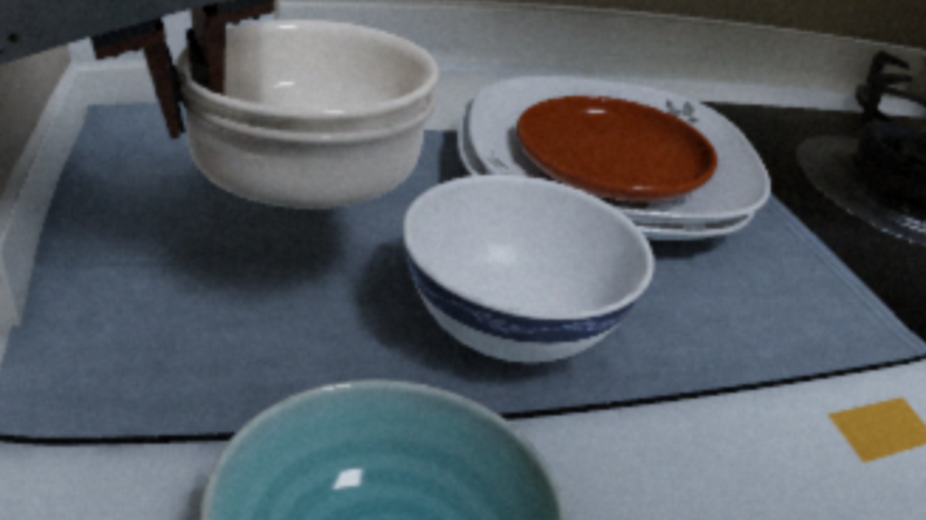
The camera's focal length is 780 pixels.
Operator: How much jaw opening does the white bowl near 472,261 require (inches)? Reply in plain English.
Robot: Edge to edge, the white bowl near 472,261 spans 4.5 inches.
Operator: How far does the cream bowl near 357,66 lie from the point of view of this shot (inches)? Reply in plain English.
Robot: The z-distance from the camera to the cream bowl near 357,66 is 15.4 inches.
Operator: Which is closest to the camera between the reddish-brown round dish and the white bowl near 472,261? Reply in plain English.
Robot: Measured from the camera, the closer of the reddish-brown round dish and the white bowl near 472,261 is the white bowl.
